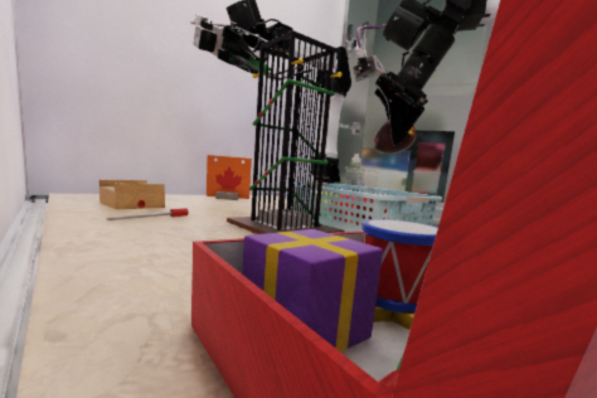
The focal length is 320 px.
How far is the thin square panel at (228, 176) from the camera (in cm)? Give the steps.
Actual span ≈ 13.9 cm
Edges: (206, 175), (250, 178)
Span in pixels = √((250 − 206)² + (178 − 175)²) = 44 px
Depth = focal length × actual span ÷ span in pixels = 320 × 13.9 ÷ 44 = 101.1 cm
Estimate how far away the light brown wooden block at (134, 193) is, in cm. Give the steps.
Actual span ≈ 14.5 cm
Edges: (99, 193), (164, 193)
Span in pixels = 164 − 99 = 65 px
Depth = focal length × actual span ÷ span in pixels = 320 × 14.5 ÷ 65 = 71.4 cm
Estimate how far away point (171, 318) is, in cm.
24.4
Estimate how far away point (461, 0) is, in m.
0.536
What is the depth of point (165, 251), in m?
0.413
